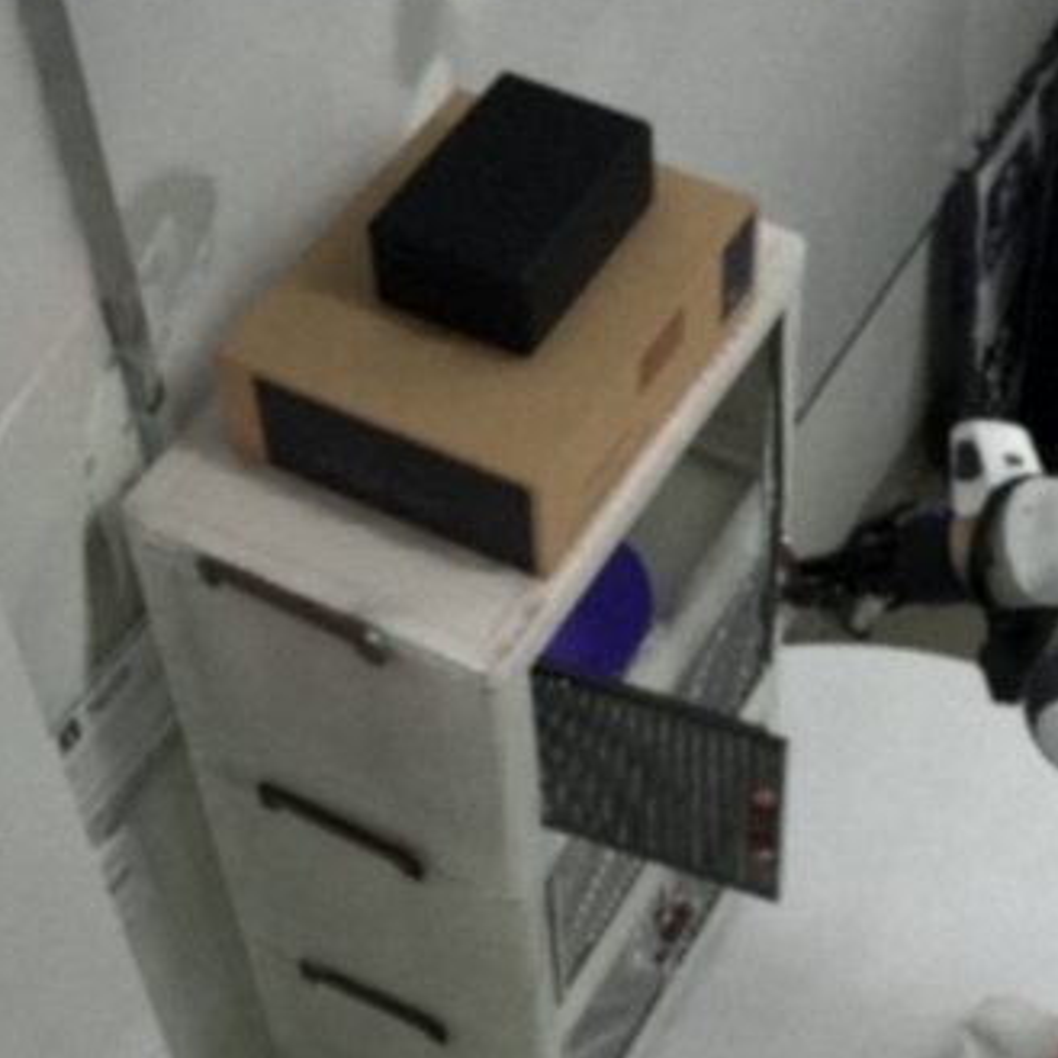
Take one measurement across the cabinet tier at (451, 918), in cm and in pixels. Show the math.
True span ~ 33.5 cm
Endpoints: (216, 840), (601, 969)
Span in the image = sqrt((601 - 216)**2 + (969 - 840)**2) = 406 px
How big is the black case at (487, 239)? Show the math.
True span ~ 19.2 cm
Endpoints: (424, 321), (596, 103)
Span in the image = sqrt((596 - 424)**2 + (321 - 103)**2) = 278 px
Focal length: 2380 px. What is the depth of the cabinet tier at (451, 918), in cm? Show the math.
Depth = focal length * true span / span in the image = 2380 * 33.5 / 406 = 196.4 cm
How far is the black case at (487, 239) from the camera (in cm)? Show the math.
Depth = focal length * true span / span in the image = 2380 * 19.2 / 278 = 164.4 cm
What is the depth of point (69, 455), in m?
1.58
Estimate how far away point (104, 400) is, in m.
1.59
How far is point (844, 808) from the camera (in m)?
2.47
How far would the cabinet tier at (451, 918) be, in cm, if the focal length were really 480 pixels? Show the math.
Depth = focal length * true span / span in the image = 480 * 33.5 / 406 = 39.6 cm
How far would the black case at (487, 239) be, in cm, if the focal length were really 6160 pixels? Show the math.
Depth = focal length * true span / span in the image = 6160 * 19.2 / 278 = 425.4 cm
